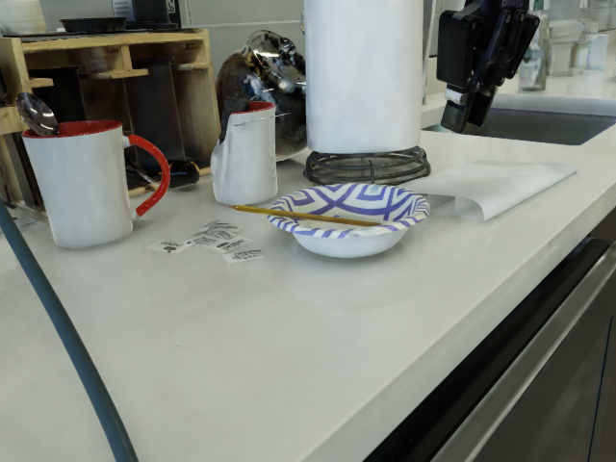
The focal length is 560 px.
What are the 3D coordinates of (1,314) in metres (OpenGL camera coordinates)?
(-0.233, -0.064, -0.437)

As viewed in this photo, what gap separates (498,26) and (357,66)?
0.223 m

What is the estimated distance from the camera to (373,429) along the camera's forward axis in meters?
0.325

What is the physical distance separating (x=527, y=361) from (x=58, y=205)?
0.439m

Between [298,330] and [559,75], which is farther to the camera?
[559,75]

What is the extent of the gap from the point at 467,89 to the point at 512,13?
0.238ft

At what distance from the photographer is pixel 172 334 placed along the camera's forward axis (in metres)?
0.394

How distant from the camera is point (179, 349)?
37.4 centimetres

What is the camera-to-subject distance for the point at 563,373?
0.474 meters

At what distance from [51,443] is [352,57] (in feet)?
1.654

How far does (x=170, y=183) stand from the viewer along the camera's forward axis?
28.40 inches

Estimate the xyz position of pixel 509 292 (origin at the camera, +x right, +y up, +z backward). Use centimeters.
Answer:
(16.7, -5.1, -45.8)

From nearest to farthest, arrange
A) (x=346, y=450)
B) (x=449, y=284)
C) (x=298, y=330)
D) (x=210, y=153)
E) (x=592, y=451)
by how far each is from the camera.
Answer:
(x=346, y=450), (x=298, y=330), (x=449, y=284), (x=592, y=451), (x=210, y=153)

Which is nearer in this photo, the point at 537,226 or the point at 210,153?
the point at 537,226

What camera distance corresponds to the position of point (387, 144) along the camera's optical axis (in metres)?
0.689

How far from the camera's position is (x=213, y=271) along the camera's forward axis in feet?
1.602

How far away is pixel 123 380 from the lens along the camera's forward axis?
346 mm

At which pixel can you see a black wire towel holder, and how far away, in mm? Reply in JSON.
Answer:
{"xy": [419, 156], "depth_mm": 715}

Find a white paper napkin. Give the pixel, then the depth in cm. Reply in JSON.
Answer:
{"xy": [458, 194], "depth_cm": 58.1}
